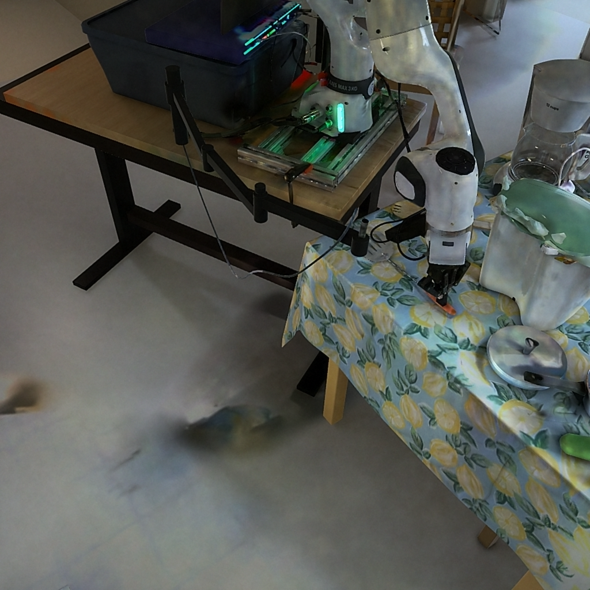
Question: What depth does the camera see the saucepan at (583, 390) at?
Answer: roughly 105 centimetres

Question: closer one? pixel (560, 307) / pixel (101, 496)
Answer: pixel (560, 307)

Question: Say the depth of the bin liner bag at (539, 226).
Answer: roughly 108 centimetres

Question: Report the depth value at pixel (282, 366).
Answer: roughly 207 centimetres

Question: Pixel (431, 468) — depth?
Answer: roughly 131 centimetres

